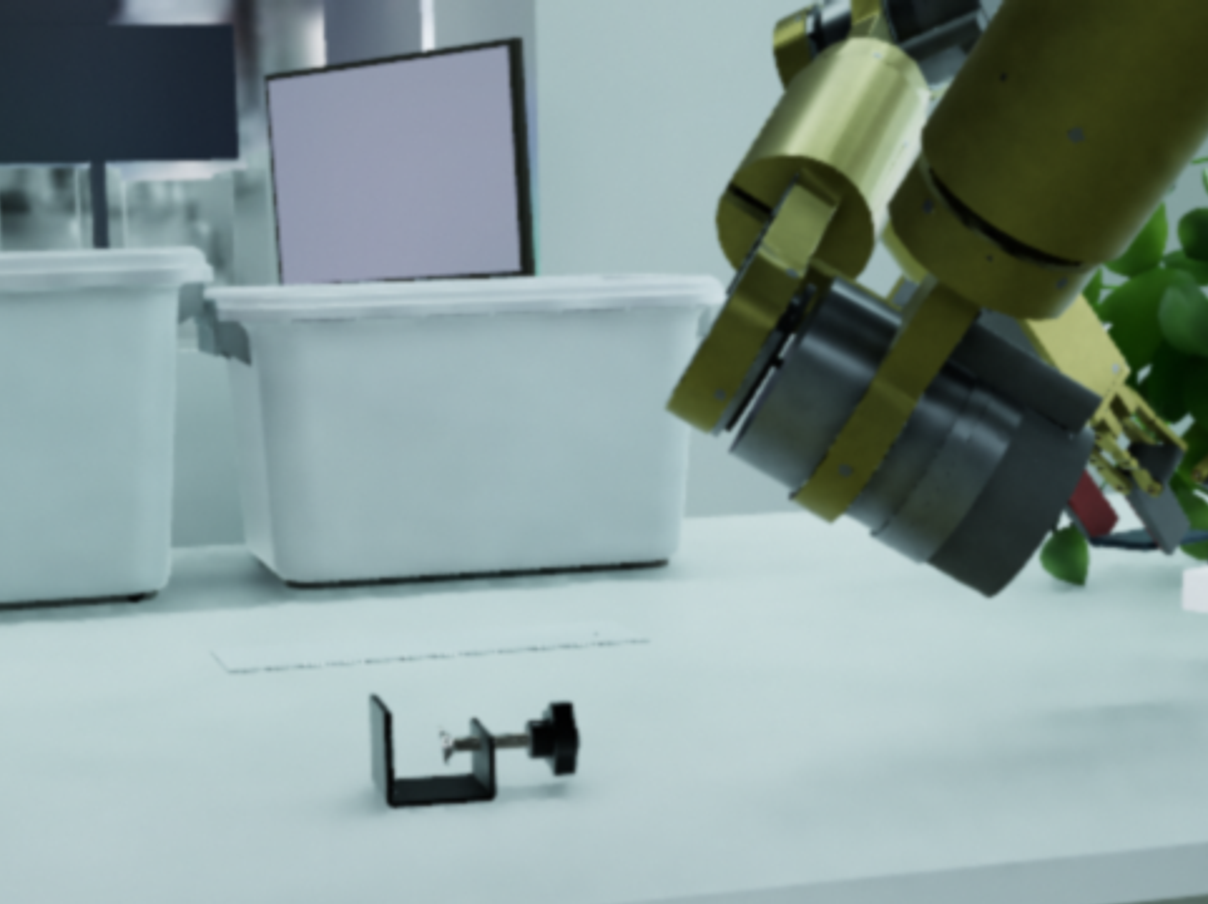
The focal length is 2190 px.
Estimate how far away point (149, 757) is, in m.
1.20
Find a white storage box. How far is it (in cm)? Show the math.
Position in the image: (408, 398)
Endpoints: (236, 444), (688, 448)
Span in pixels = sqrt((688 - 236)**2 + (448 - 444)**2) = 452 px
Real span ~ 37.3 cm
Depth = focal length * real span / span in pixels = 2190 * 37.3 / 452 = 180.7 cm
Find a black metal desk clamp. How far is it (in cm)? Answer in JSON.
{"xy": [561, 759], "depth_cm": 109.1}
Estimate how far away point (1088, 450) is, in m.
0.80
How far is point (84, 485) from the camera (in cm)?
168.3
